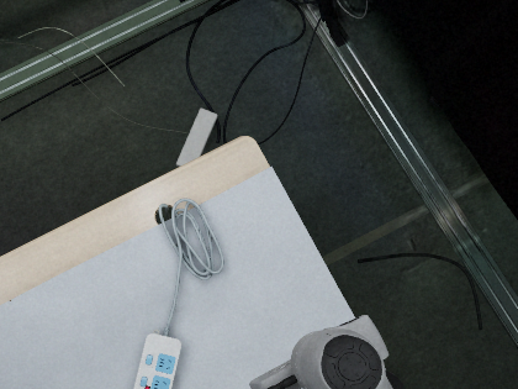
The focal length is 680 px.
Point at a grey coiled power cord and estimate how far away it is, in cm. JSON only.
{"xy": [202, 272], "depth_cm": 138.3}
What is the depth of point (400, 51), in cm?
220.5
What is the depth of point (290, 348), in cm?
136.6
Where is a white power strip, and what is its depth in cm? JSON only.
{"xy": [147, 383], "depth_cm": 131.7}
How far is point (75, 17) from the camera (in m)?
2.205
